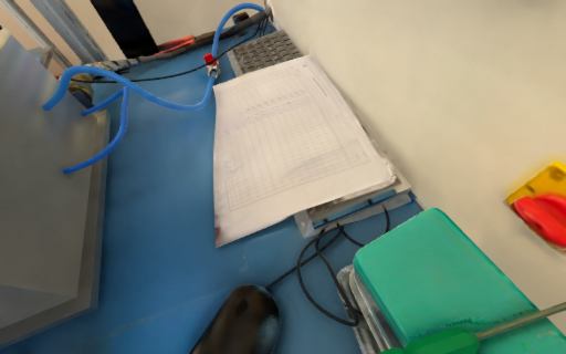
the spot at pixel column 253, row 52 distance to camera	50.6 cm
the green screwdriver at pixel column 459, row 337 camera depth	11.9 cm
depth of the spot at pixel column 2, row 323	25.3 cm
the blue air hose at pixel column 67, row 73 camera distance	29.3 cm
